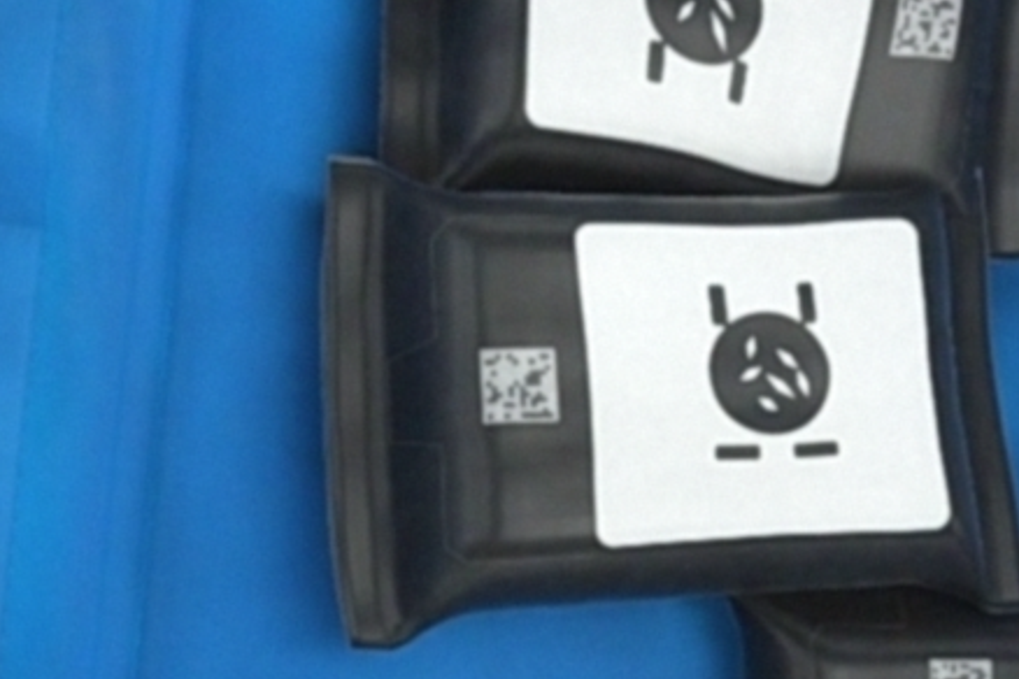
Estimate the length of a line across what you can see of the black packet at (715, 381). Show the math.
Actual size ≈ 12.8 cm
Opposite edges: (323, 405), (995, 364)
Size in pixels = sqrt((995 - 323)^2 + (405 - 364)^2) = 673 px
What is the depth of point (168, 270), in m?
0.273
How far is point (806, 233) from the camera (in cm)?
26.0
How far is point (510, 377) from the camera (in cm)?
24.5
